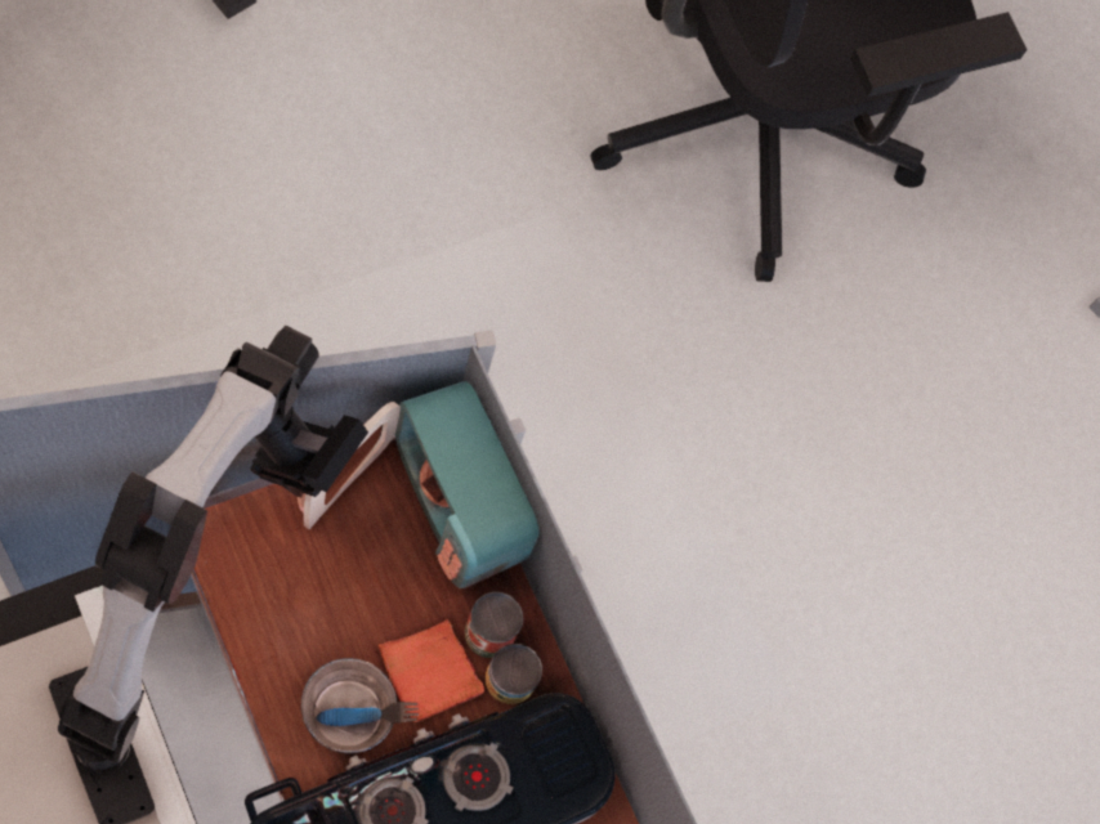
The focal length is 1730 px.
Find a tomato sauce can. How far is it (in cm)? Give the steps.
Location: (495, 627)
Edges: (470, 613), (516, 636)
Size in pixels = sqrt((516 - 470)^2 + (636 - 613)^2) = 51 px
Physical size: about 6.4 cm
Depth = focal length * physical size / size in pixels = 1730 * 6.4 / 51 = 217.1 cm
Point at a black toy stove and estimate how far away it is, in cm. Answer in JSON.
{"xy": [493, 786], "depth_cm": 211.1}
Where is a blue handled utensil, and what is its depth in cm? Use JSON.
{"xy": [354, 716], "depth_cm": 214.6}
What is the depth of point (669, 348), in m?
3.174
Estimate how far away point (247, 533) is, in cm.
223.6
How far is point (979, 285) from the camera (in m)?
3.276
